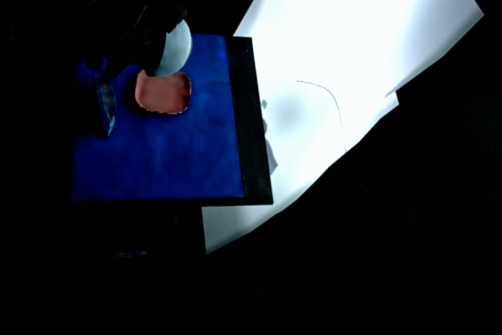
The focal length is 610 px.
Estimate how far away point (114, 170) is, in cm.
140.6
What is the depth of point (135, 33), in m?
1.124
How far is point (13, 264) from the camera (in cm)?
157.9
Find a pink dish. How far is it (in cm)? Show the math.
Location: (154, 95)
Opposite edges: (135, 90), (190, 93)
Apparent size = √((190 - 135)² + (93 - 90)²) = 55 px
Physical size ≈ 13.5 cm
Distance from the camera = focal length × physical size / apparent size = 610 × 13.5 / 55 = 149.7 cm
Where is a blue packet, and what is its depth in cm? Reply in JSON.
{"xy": [107, 105], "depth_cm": 139.6}
